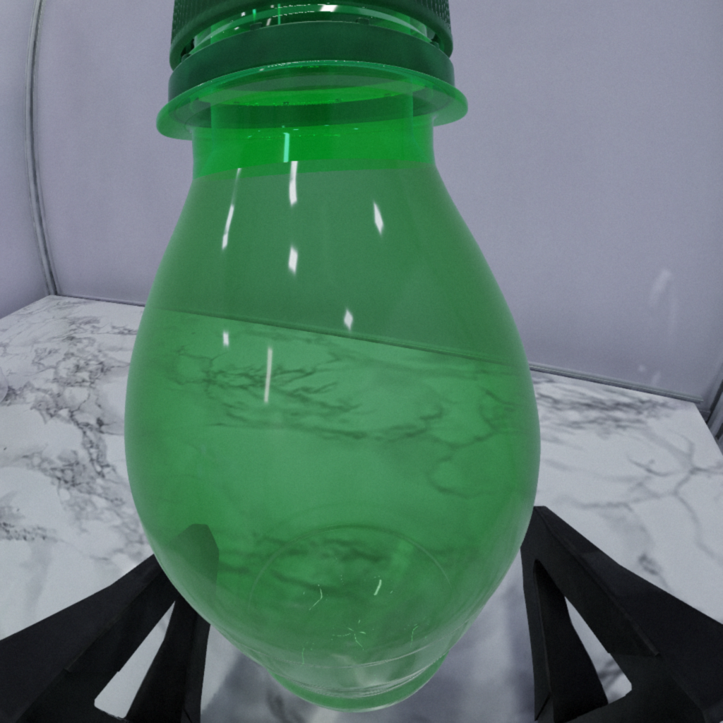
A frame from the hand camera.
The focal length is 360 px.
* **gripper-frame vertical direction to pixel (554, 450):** down
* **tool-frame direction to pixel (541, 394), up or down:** down
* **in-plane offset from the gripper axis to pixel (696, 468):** right: 21.5 centimetres / down: 4.3 centimetres
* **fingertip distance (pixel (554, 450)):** 14.7 centimetres
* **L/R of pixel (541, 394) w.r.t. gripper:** right
